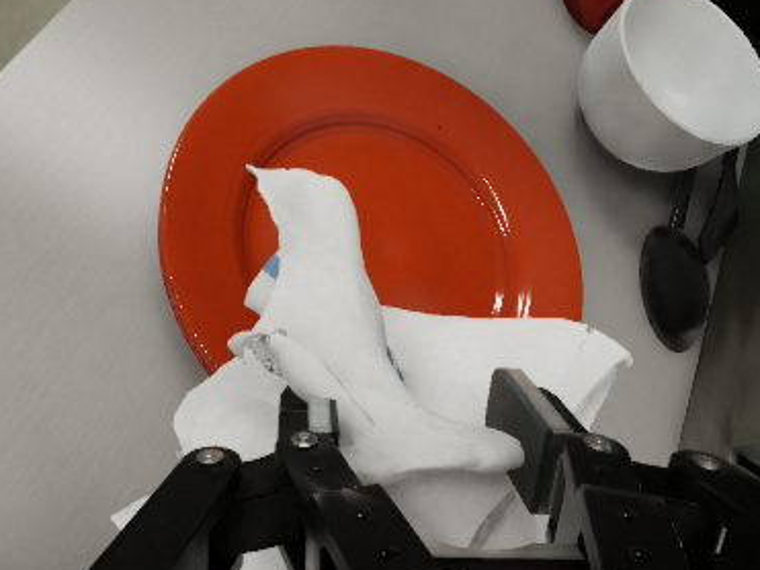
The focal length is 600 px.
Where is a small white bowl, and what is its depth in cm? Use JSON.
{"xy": [666, 105], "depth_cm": 47.6}
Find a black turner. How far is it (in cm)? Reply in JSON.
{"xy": [709, 238], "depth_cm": 43.6}
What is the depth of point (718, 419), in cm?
38.9
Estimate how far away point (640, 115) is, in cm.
39.5
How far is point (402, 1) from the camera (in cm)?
44.5
